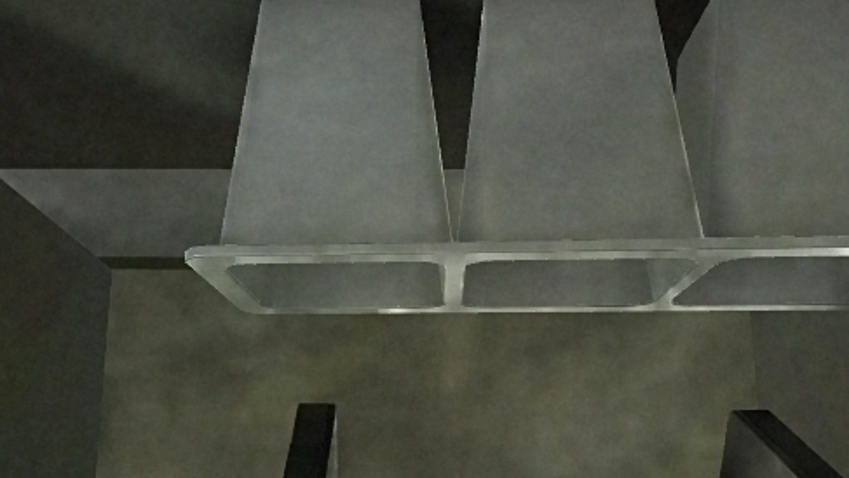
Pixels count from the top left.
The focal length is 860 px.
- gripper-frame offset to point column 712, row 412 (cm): right 11.9; down 7.5; forward 18.0
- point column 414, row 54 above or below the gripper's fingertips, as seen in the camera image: above
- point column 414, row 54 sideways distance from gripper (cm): left 2.1
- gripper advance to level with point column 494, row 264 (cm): 2.6
